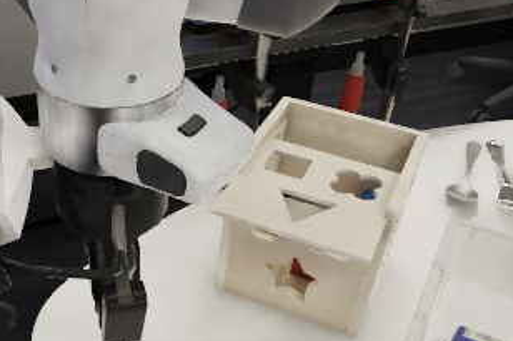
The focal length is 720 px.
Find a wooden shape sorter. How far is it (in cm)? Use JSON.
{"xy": [347, 265], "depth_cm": 60.3}
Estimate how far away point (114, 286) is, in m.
0.465
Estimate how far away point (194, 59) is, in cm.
75.9
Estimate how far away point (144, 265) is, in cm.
70.8
